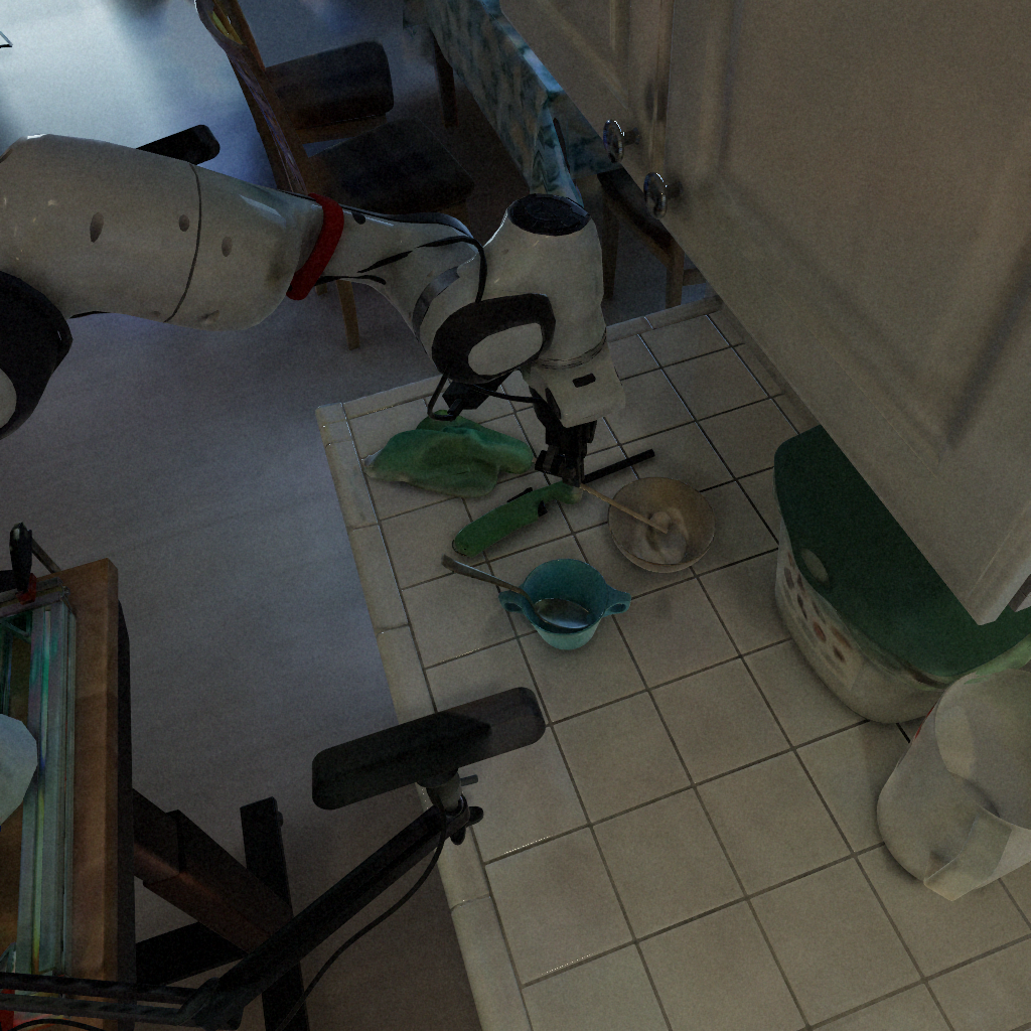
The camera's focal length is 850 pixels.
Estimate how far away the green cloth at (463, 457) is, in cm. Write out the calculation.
Actual size ≈ 19.4 cm
Edges: (388, 440), (525, 471)
Apparent size = sqrt((525 - 388)^2 + (471 - 440)^2) = 140 px
Distance from the camera = focal length * actual size / apparent size = 850 * 19.4 / 140 = 117.8 cm
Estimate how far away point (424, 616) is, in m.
1.003
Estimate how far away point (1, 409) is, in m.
0.510
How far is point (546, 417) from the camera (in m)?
0.873
